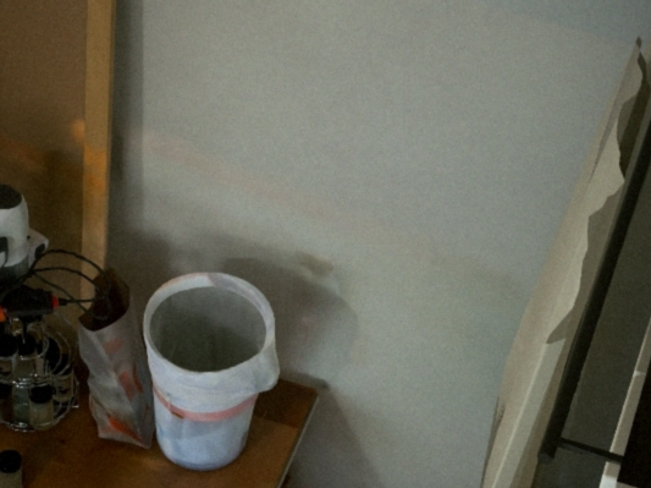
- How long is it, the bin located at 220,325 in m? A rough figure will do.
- close to 0.4 m
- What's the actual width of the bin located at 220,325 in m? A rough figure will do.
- 0.2 m or so.
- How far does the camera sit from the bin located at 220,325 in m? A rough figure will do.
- 3.9 m.
